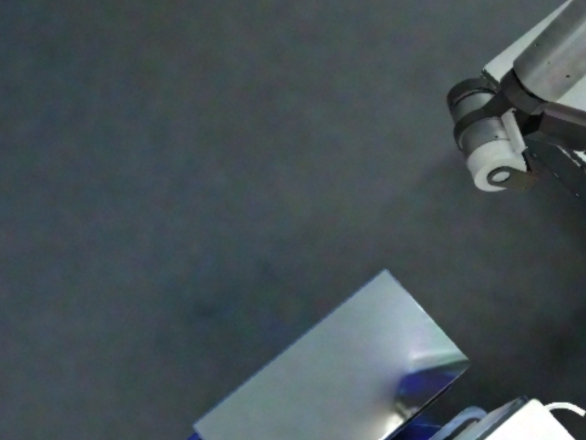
Need depth of pixel (431, 343) from the camera. Tell me briefly.

Looking through the camera, pixel (431, 343) is about 1.3 metres away.

Checking: how far is pixel (363, 296) from my camera right now? Tell me briefly.

Pixel (363, 296) has a depth from the camera of 1.4 metres.

For this image, determine the depth of pixel (436, 348). Answer in a sentence.

From the look of it, pixel (436, 348) is 1.3 metres from the camera.

How far away from the viewer does pixel (235, 422) sit? Tell me briefly.

In camera coordinates, pixel (235, 422) has a depth of 1.3 metres.

Pixel (363, 296) is how far from pixel (326, 412)? Answer in a sentence.

In the real scene, pixel (326, 412) and pixel (363, 296) are separated by 0.2 metres, point to point.

